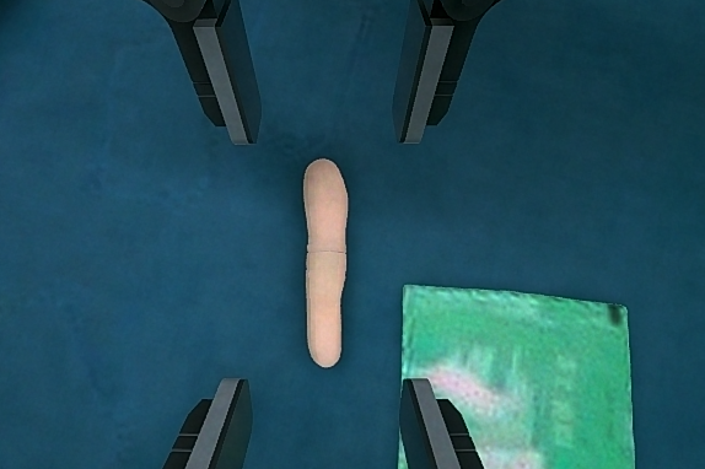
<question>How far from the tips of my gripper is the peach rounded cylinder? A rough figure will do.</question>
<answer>5 centimeters</answer>
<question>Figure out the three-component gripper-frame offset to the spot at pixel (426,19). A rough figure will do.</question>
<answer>right 2 centimeters; up 10 centimeters; forward 2 centimeters</answer>
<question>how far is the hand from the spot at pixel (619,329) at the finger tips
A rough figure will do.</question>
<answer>14 centimeters</answer>
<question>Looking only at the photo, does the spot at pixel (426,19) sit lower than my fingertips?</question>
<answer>no</answer>
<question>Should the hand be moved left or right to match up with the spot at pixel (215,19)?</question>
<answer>left</answer>
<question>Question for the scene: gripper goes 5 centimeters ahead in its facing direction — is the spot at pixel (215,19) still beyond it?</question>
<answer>no</answer>
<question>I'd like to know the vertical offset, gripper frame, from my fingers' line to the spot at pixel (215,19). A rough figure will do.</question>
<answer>up 10 centimeters</answer>
